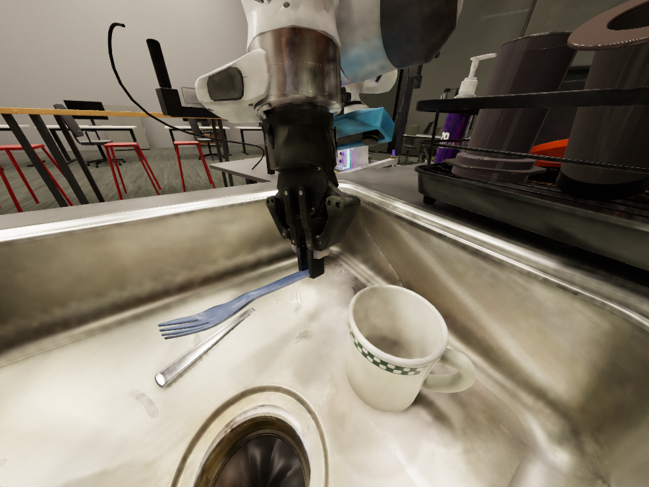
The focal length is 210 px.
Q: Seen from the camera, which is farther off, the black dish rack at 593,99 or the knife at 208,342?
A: The knife.
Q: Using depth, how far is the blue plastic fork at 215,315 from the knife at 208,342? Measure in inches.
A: 3.2 inches.
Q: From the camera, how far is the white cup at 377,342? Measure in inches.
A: 9.5 inches.
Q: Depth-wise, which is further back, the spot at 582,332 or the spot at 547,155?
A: The spot at 547,155.
